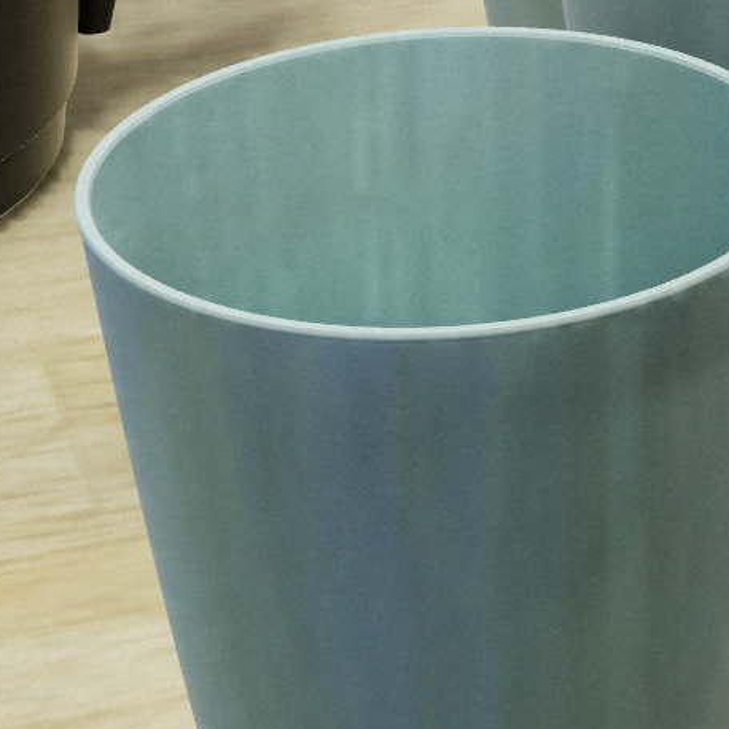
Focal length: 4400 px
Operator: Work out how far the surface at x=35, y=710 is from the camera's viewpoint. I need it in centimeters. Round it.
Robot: 67
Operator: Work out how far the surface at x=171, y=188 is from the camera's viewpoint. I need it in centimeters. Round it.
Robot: 56
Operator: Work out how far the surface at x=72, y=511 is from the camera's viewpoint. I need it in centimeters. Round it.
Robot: 73
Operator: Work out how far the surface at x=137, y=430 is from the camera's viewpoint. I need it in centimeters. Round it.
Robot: 53
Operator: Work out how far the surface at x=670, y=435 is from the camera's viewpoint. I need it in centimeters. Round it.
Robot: 51
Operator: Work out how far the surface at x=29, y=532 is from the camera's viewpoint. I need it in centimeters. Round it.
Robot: 72
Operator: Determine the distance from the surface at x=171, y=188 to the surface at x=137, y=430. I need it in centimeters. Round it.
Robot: 4
